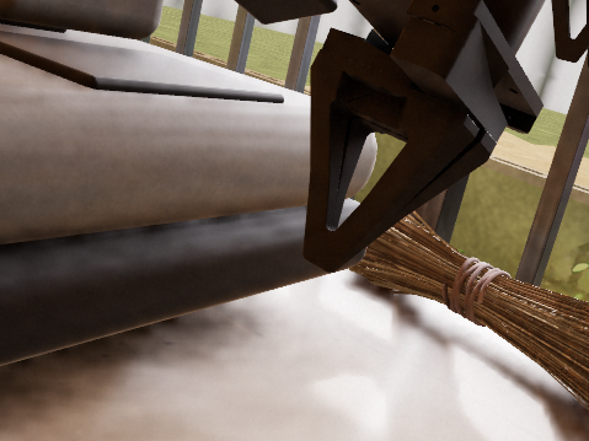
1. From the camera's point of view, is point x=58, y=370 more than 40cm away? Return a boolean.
True
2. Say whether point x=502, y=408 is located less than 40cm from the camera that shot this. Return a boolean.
False
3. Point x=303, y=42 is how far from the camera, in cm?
114.2cm
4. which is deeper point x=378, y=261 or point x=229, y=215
Point x=378, y=261
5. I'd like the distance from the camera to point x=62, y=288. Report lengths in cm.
42.2cm
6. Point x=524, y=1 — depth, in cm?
26.6cm
